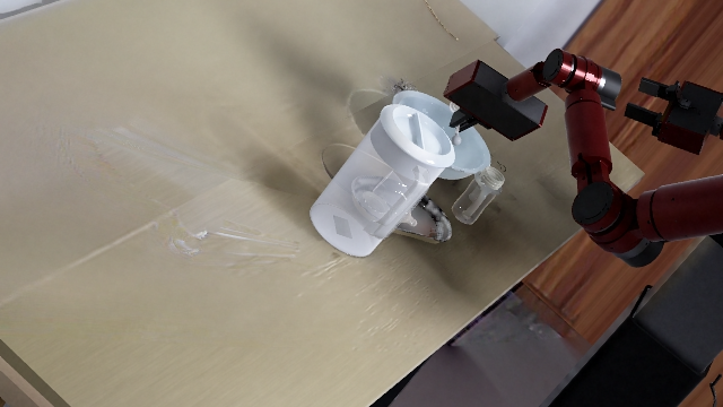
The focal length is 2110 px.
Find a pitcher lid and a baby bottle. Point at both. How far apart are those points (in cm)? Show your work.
Pitcher lid: pixel (425, 137), depth ≈ 323.6 cm
Baby bottle: pixel (488, 179), depth ≈ 351.9 cm
Offset in the image plane ≈ 12.9 cm
Depth offset = 351.9 - 323.6 = 28.3 cm
Distance = √(offset in the image plane² + depth offset²) = √(12.9² + 28.3²) = 31.1 cm
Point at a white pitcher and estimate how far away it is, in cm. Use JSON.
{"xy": [349, 215], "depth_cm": 323.5}
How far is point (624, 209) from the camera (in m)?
3.197
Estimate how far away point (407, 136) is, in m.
3.205
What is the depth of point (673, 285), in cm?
352.4
